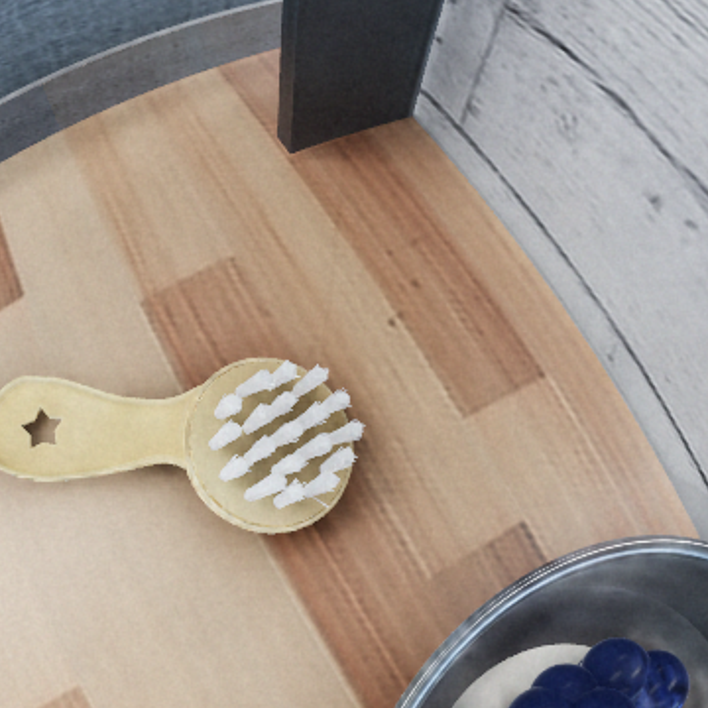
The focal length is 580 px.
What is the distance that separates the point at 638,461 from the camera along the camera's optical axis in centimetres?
15.0

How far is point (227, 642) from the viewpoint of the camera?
120mm

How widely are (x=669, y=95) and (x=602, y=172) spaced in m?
0.03

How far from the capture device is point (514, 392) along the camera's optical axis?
0.507ft

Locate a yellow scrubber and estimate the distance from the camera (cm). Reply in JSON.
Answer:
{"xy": [238, 419], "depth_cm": 12.5}

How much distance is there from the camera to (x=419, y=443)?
5.73 inches

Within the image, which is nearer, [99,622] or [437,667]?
[437,667]

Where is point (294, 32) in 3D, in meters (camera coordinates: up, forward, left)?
(0.086, 0.139, 0.016)

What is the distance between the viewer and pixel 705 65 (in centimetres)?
9.2

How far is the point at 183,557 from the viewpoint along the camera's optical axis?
0.13m

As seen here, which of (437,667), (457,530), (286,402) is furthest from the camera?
(457,530)

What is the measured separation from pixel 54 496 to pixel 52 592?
0.02 metres

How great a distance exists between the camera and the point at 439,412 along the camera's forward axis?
0.15 metres

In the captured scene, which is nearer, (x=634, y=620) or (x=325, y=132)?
(x=634, y=620)

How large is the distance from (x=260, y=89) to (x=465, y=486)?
15.5 cm

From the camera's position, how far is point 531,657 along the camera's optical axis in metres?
0.12

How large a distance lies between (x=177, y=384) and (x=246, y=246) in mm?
46

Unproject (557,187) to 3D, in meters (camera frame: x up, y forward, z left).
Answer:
(0.048, 0.149, -0.054)
